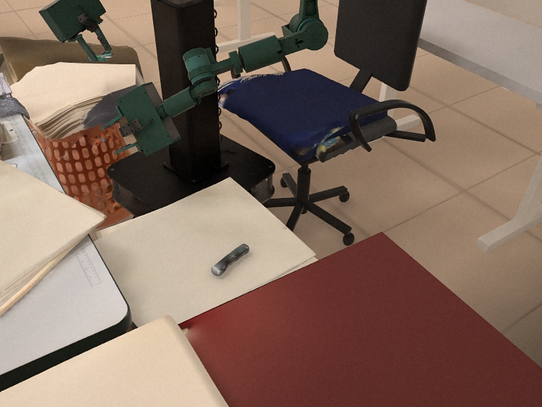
How far does the grey cloth @ (13, 109) lie from the point of view of this shot? Tell me briefly.
Looks like 1.48 metres.

From this vantage point, how far off is the blue seat @ (323, 106)? Tell me briefly.
1.79 metres or so.

What depth would a depth sensor at the camera report for pixel (101, 113)? Tell me briefly.
Approximately 1.91 metres.

What depth would a depth sensor at the camera report for pixel (140, 203)? Tell me briefly.
Close to 1.86 metres.

